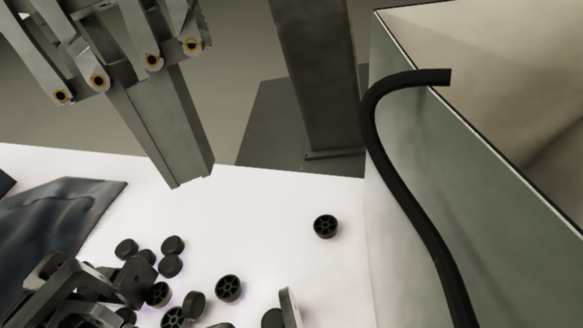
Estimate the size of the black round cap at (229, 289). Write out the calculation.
True span ≈ 2.4 cm
Opposite edges: (219, 279), (238, 297)
Span in pixels = √((238 - 219)² + (297 - 279)²) = 26 px
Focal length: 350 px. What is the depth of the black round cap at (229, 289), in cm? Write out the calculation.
Distance from the camera = focal length · true span / span in pixels = 350 · 2.4 / 26 = 32.3 cm
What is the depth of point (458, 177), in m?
0.083
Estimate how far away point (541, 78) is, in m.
0.172
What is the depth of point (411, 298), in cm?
14.2
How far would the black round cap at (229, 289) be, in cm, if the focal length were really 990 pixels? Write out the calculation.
Distance from the camera = focal length · true span / span in pixels = 990 · 2.4 / 26 = 91.4 cm
